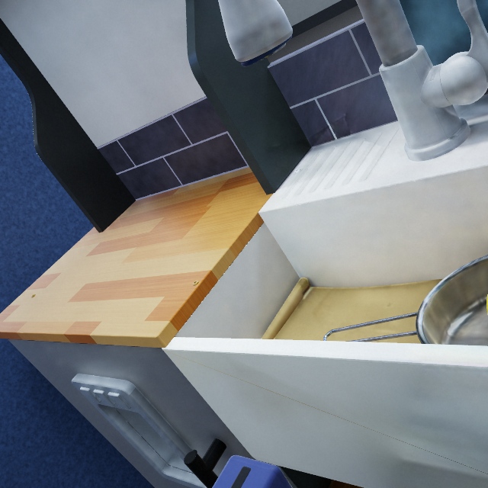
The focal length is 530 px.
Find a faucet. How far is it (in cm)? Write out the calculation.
Pixel: (246, 41)
Edge pixels: (226, 36), (283, 11)
Size in the image = √((283 − 226)² + (36 − 11)²) = 62 px
True size ≈ 3.4 cm
Distance from the camera = focal length × true size / size in the image = 530 × 3.4 / 62 = 29.1 cm
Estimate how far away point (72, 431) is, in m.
0.786
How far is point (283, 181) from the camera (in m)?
0.522
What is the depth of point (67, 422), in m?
0.781
